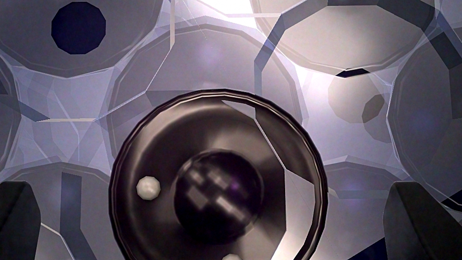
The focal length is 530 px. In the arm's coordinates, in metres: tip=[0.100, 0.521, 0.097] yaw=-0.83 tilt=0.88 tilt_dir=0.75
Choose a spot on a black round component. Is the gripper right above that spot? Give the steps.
Black round component: pixel (209, 209)
Going straight down, the gripper lands at: (214, 201)
Error right in the image: about -0.001 m
Error up in the image: about -0.001 m
Image right, in the arm's axes = (cos(yaw), sin(yaw)) = (cos(-0.83), sin(-0.83)) = (0.675, -0.738)
Image up, in the arm's axes = (-sin(yaw), cos(yaw)) = (0.738, 0.675)
Move = error right * image right + error up * image up = -0.001 * (0.675, -0.738) + (-0.001) * (0.738, 0.675) = (-0.001, 0.000) m
New position = tip + move = (0.100, 0.521) + (-0.001, 0.000) = (0.099, 0.521) m
Distance to move = sqrt((-0.001)^2 + 0.000^2) = 0.001 m
Lined up (within 0.02 m)? 0.001 < 0.02, so yes
